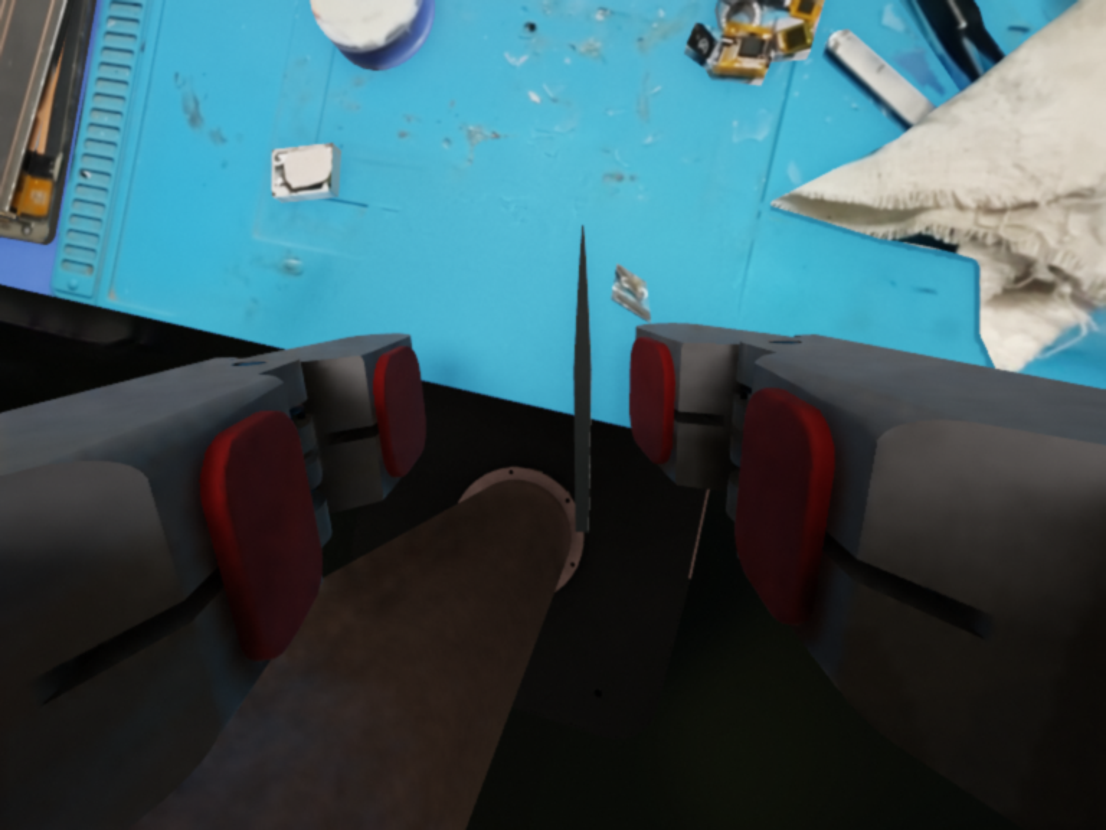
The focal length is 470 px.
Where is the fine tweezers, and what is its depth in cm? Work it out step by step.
Location: (582, 306)
Endpoints: (582, 224), (582, 531)
Apparent span = 531 − 224 = 307 px
Physical span ≈ 11.8 cm
Distance from the camera = focal length × physical span / apparent span = 470 × 11.8 / 307 = 18.1 cm
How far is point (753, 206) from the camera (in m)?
0.172
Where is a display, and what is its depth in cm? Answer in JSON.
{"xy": [30, 225], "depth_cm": 21.6}
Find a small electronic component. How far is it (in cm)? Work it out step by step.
Location: (320, 169)
Endpoints: (272, 176), (339, 169)
Apparent span = √((339 − 272)² + (176 − 169)²) = 67 px
Physical span ≈ 2.9 cm
Distance from the camera = focal length × physical span / apparent span = 470 × 2.9 / 67 = 20.3 cm
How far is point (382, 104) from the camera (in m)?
0.194
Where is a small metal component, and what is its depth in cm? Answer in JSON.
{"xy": [631, 297], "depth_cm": 17.7}
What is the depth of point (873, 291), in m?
0.167
